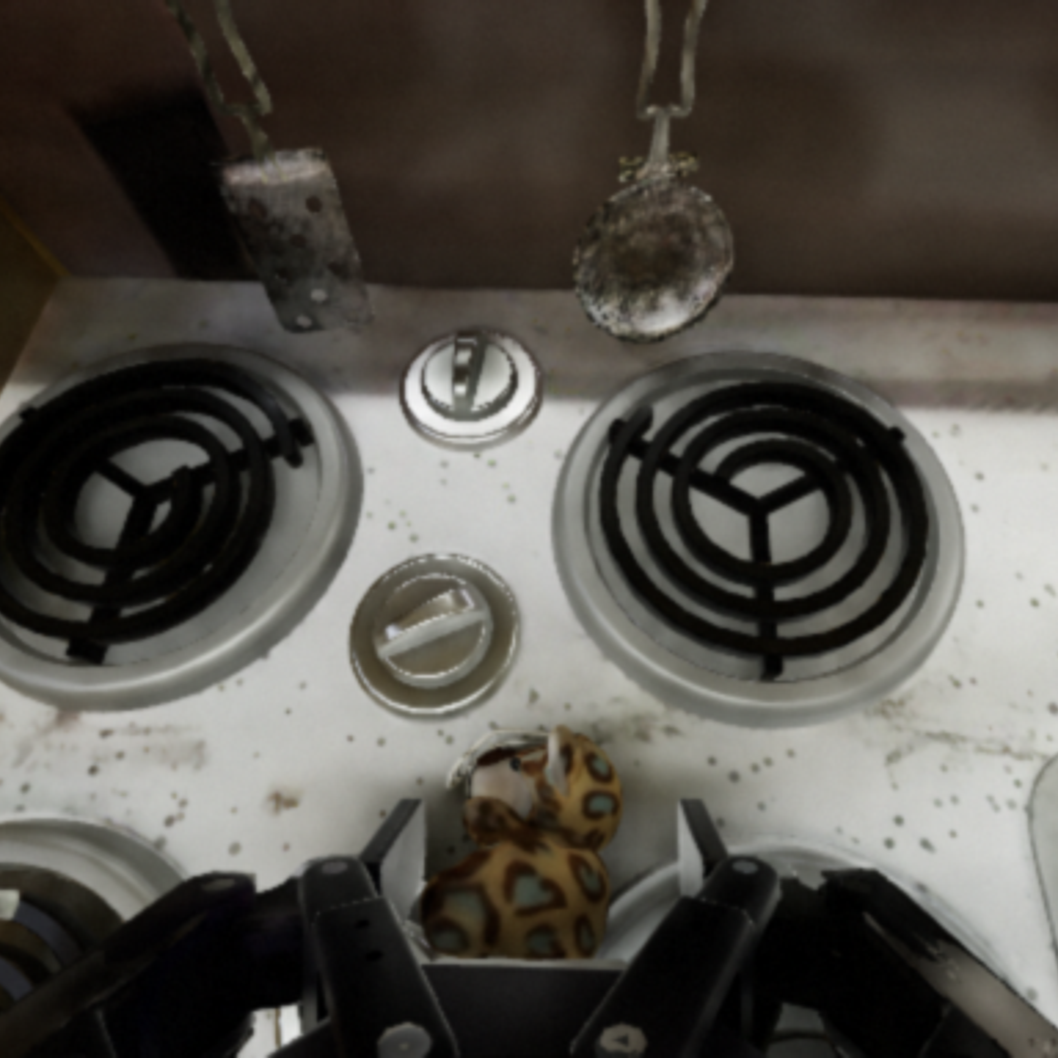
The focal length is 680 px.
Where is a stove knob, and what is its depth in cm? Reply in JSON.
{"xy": [455, 376], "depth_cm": 23.5}
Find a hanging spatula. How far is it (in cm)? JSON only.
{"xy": [274, 252], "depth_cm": 18.6}
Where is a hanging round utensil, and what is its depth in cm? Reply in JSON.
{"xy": [681, 263], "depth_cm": 19.3}
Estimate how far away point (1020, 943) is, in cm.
17.9
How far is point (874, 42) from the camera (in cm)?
19.1
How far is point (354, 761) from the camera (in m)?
0.199
